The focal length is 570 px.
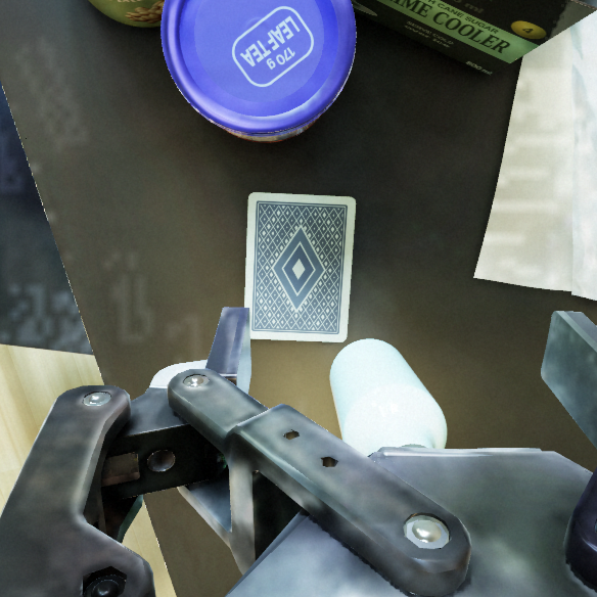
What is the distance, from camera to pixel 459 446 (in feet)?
1.187

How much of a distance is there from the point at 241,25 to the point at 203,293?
15.1 centimetres

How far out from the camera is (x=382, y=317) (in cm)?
34.7

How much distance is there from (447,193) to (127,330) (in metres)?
0.210

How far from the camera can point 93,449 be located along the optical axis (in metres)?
0.094

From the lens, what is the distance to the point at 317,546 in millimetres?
79

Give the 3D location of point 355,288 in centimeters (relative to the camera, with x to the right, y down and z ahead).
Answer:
(3.5, -0.6, 34.4)

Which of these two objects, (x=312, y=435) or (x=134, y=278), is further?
(x=134, y=278)

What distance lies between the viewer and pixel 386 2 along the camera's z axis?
28.7 cm

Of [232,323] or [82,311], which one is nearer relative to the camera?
[232,323]

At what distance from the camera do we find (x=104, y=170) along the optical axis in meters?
0.330

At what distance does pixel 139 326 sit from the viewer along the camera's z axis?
0.346 metres

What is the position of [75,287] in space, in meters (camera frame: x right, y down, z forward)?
(-0.134, -0.006, 0.341)

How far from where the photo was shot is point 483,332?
1.147ft

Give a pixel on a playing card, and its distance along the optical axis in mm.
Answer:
(293, 264), 340 mm

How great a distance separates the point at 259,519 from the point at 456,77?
0.297 meters

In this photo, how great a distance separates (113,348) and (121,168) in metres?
0.108

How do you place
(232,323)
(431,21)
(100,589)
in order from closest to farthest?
(100,589) < (232,323) < (431,21)
